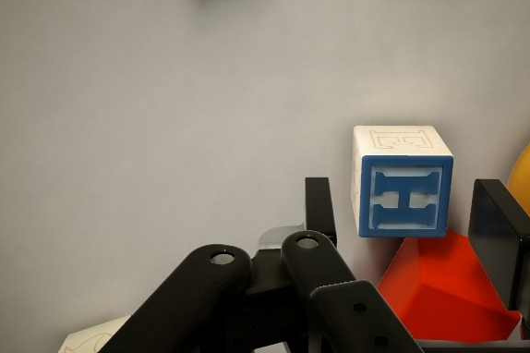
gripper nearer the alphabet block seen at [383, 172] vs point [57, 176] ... the alphabet block seen at [383, 172]
